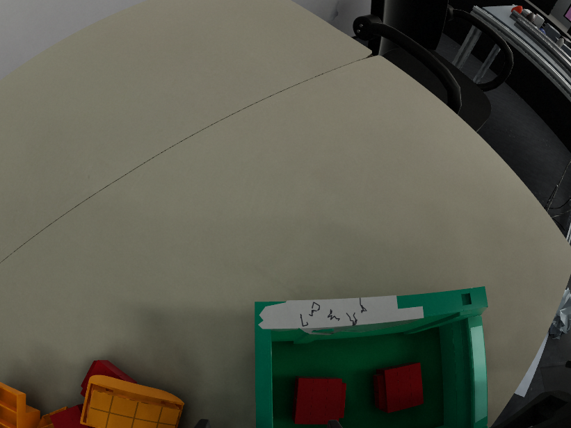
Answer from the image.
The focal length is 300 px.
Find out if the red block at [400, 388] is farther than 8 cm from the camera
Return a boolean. true
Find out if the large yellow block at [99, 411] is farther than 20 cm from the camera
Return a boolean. false
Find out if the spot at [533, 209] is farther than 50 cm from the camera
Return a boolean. false
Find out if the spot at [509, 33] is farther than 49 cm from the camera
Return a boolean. true
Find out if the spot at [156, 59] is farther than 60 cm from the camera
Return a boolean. false
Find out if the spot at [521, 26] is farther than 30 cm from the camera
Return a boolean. true
